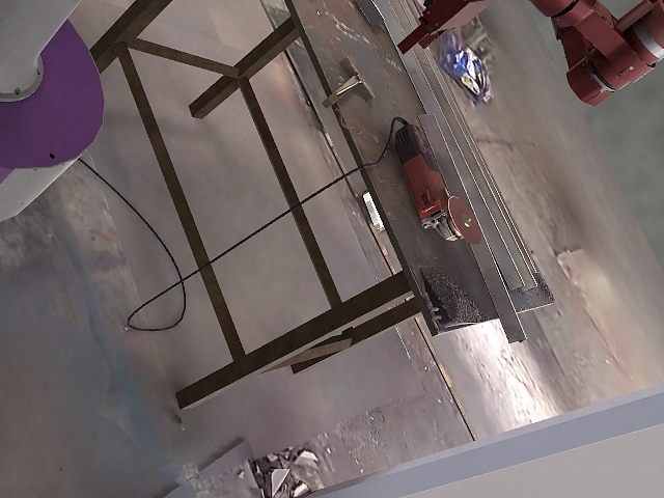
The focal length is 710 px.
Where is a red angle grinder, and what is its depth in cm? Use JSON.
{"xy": [410, 136], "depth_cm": 143.6}
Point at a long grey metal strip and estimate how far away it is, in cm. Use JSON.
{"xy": [482, 249], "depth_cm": 154.4}
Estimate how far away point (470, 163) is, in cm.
172.2
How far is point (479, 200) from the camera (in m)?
1.661
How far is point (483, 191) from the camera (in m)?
1.704
